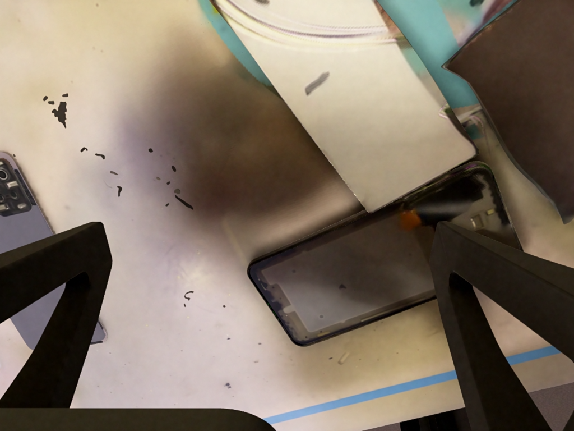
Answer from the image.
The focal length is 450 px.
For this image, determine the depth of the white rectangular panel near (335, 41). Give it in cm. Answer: Close to 24.1 cm.
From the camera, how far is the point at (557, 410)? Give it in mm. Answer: 1270 mm, roughly.
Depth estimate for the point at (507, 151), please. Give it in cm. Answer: It's about 25.5 cm away.
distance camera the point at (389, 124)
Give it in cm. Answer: 25.4 cm from the camera.
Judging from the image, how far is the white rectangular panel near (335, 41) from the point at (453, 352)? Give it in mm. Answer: Just about 182 mm.
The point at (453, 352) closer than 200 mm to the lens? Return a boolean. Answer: true
